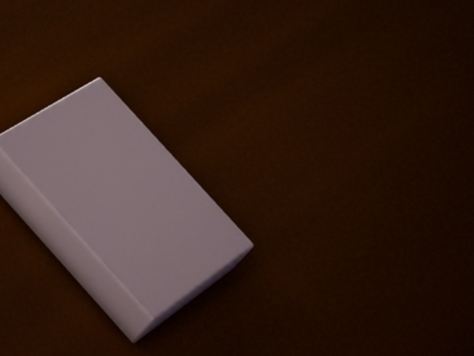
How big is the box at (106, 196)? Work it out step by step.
Actual size ≈ 9.2 cm
Edges: (34, 114), (195, 296)
Size in the image = √((195 - 34)² + (296 - 114)²) = 243 px
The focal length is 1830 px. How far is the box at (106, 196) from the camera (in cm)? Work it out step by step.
Distance = focal length × actual size / size in the image = 1830 × 9.2 / 243 = 69.3 cm
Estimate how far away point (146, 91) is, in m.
0.75
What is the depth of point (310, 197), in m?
0.76
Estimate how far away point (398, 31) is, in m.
0.85
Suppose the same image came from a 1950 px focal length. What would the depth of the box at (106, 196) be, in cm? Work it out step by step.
Distance = focal length × actual size / size in the image = 1950 × 9.2 / 243 = 73.8 cm
